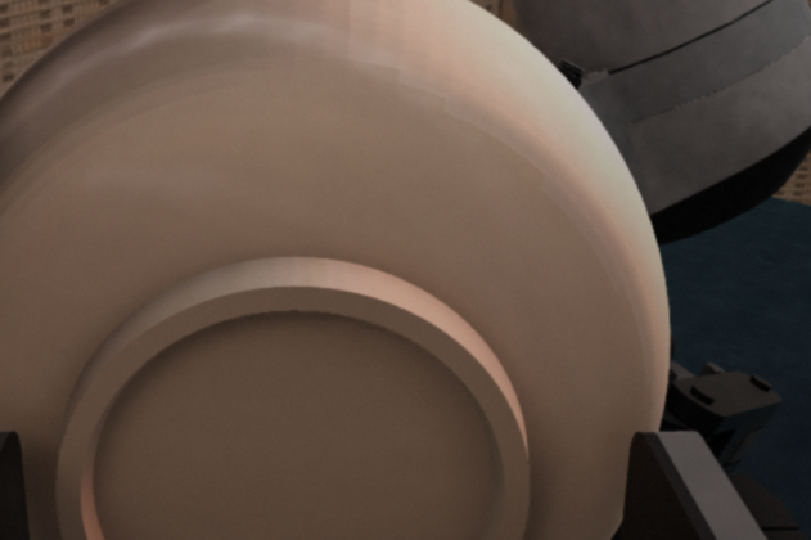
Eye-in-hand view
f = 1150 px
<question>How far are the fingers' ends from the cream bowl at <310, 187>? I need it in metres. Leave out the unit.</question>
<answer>0.038</answer>
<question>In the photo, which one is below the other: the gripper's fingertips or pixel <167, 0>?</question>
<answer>The gripper's fingertips.</answer>
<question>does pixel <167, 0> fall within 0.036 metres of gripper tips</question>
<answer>Nope.</answer>
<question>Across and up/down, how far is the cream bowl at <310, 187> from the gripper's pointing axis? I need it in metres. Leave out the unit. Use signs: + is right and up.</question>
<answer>[-0.002, 0.037]</answer>
